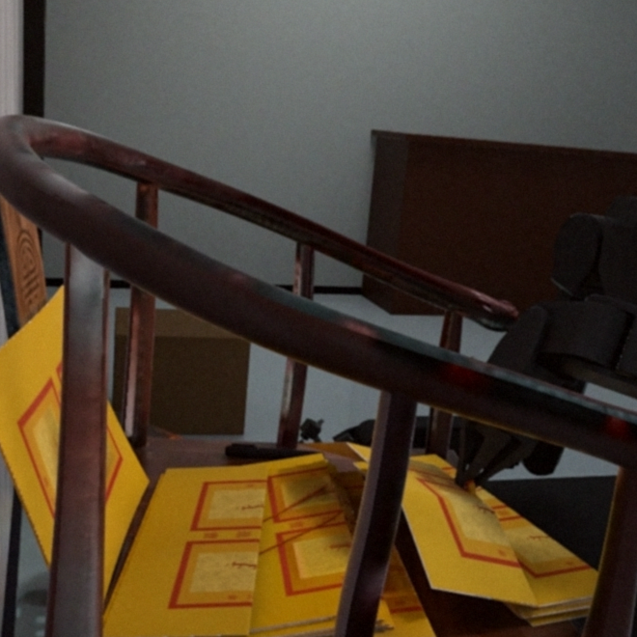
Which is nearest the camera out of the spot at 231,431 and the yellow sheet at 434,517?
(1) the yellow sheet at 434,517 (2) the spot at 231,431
1
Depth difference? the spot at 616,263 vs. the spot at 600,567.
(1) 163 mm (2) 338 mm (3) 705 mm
3
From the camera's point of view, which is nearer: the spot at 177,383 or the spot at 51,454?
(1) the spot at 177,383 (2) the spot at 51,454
2
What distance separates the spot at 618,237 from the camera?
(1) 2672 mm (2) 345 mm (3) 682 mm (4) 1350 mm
4
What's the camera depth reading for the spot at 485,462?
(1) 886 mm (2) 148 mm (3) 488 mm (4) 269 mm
1
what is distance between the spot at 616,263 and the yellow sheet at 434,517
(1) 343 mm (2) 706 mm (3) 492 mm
2
